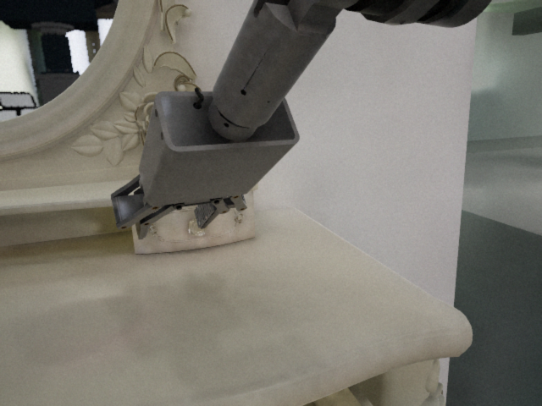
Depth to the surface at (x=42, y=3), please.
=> approx. 562 mm
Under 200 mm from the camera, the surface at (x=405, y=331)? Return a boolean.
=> false
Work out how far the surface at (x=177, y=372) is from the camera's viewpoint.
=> approx. 309 mm
